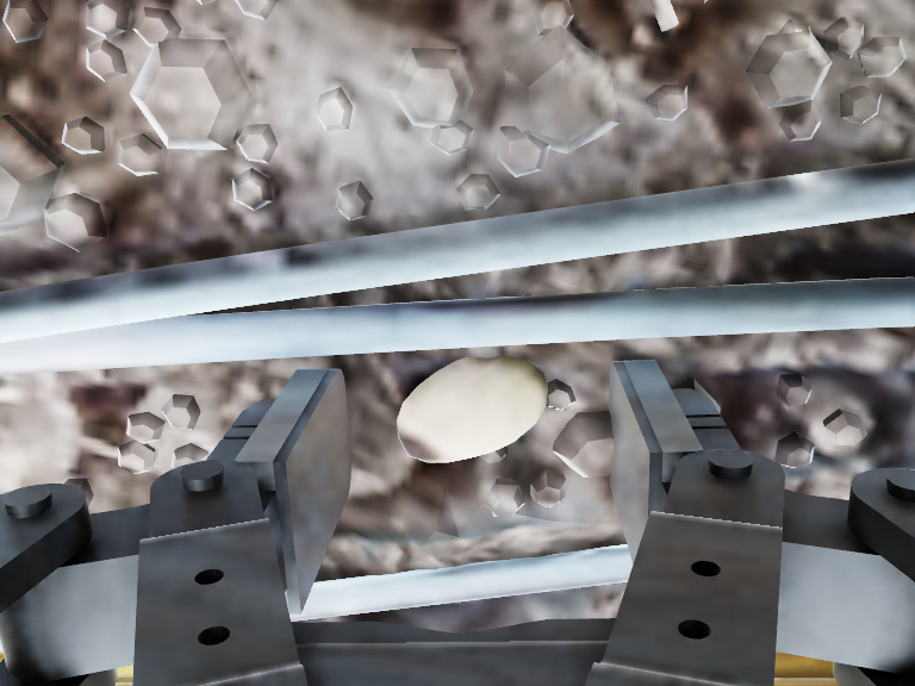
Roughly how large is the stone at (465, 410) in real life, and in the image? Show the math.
Physical span ≈ 2.5 cm
Opposite edges: (401, 443), (541, 372)
Span in pixels = sqrt((541 - 401)^2 + (443 - 372)^2) = 157 px
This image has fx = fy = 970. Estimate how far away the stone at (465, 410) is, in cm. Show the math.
Distance = focal length * physical span / span in pixels = 970 * 2.5 / 157 = 15.4 cm
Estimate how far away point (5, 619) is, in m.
0.108
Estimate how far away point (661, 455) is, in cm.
11.9
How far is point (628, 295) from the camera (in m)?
0.145
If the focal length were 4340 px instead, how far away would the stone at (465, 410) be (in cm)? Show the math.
Distance = focal length * physical span / span in pixels = 4340 * 2.5 / 157 = 69.1 cm
